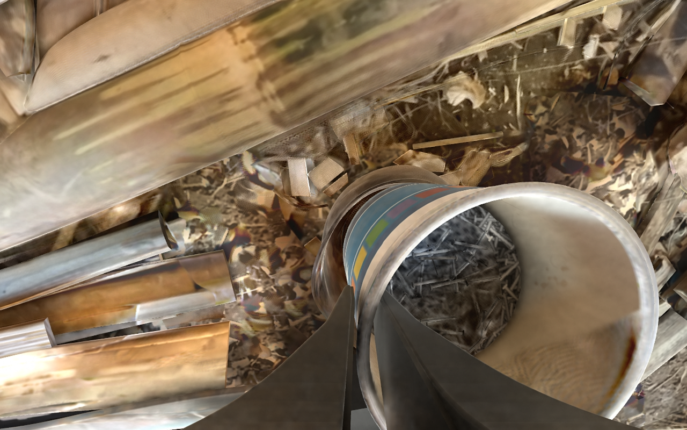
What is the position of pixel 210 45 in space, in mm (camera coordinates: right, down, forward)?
(-101, -128, 251)

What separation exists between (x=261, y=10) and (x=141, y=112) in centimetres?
12.0

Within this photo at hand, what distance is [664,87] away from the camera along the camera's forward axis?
0.360m

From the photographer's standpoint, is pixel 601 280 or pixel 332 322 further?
pixel 601 280

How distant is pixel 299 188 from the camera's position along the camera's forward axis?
35.2cm

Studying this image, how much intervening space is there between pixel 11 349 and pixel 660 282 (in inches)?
29.12

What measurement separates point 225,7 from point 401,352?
0.281 meters

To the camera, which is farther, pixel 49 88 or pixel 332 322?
pixel 49 88

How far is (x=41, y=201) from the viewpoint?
0.265 m

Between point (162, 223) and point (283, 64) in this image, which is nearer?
point (283, 64)

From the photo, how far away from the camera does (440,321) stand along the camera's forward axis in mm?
161

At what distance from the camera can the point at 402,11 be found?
248 millimetres

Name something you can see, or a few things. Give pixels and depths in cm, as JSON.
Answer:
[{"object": "long grey rod", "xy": [104, 253], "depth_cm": 34.6}, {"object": "forked chip", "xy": [481, 170], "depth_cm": 37.6}]

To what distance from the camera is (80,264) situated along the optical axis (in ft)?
1.125

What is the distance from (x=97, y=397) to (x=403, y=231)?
403mm

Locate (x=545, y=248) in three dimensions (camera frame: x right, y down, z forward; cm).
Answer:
(8.9, 1.5, 14.5)

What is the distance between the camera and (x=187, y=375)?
0.350 meters

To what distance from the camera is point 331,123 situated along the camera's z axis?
349mm
